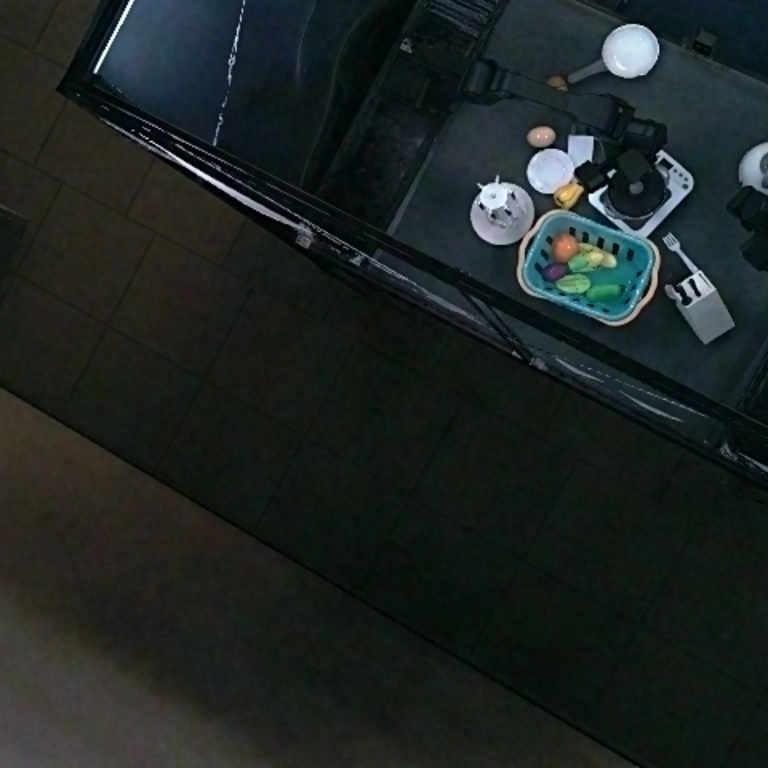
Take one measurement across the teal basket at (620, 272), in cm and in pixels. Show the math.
Physical span ≈ 28.6 cm
Opposite edges: (523, 241), (654, 291)
Apparent span = sqrt((654 - 523)^2 + (291 - 241)^2) = 140 px
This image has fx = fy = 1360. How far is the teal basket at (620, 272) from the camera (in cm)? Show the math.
Depth = focal length * physical span / apparent span = 1360 * 28.6 / 140 = 277.8 cm
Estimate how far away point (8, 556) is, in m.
2.429
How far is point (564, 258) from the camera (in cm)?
290.8
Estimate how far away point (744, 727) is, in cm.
350.0
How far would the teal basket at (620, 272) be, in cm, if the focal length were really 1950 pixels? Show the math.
Depth = focal length * physical span / apparent span = 1950 * 28.6 / 140 = 398.4 cm
